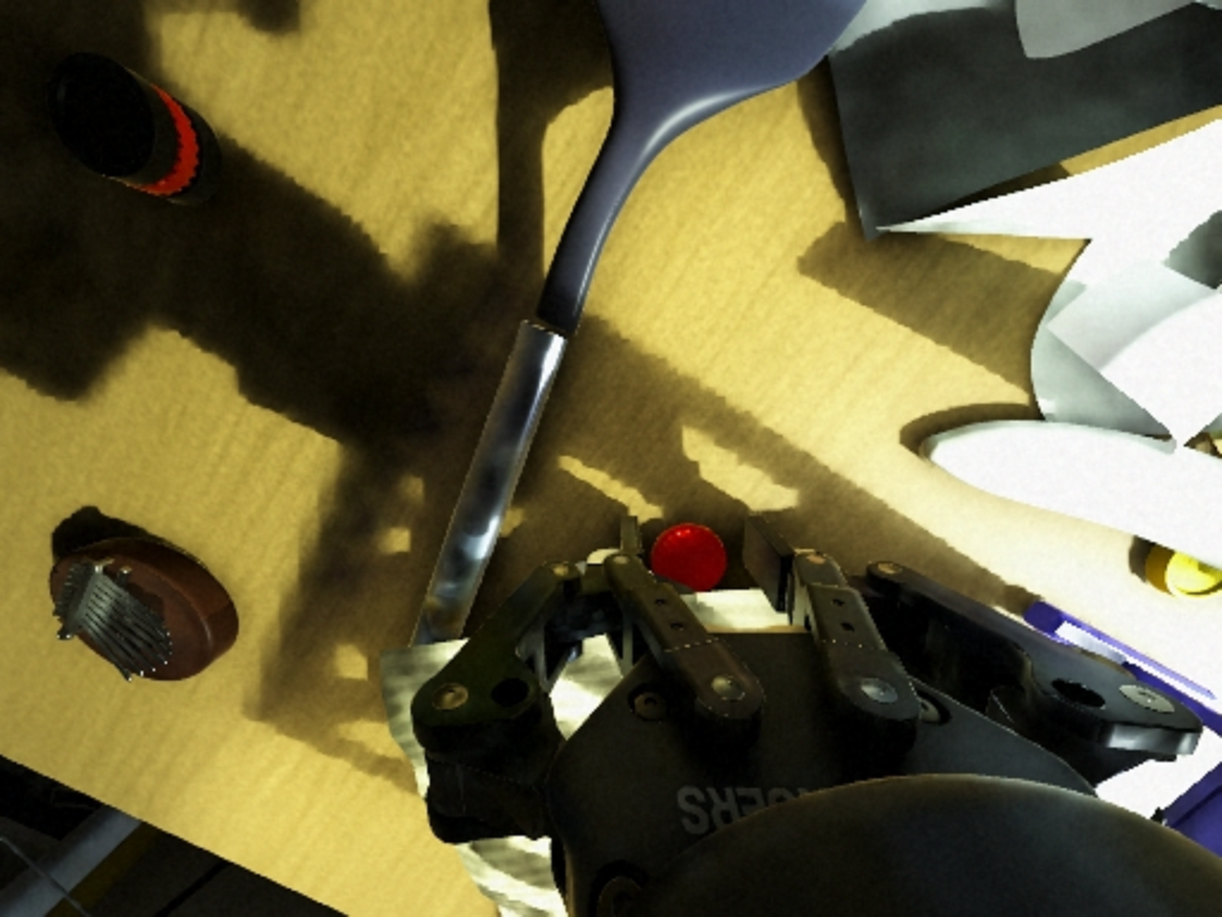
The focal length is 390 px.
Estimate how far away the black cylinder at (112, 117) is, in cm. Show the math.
Physical size ≈ 3.2 cm
Edges: (88, 167), (135, 73)
Size in the image = √((135 - 88)² + (167 - 73)²) = 105 px
Depth = focal length · physical size / size in the image = 390 · 3.2 / 105 = 11.9 cm
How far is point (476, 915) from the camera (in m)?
0.231
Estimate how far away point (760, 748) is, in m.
0.064
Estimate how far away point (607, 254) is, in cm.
14.2
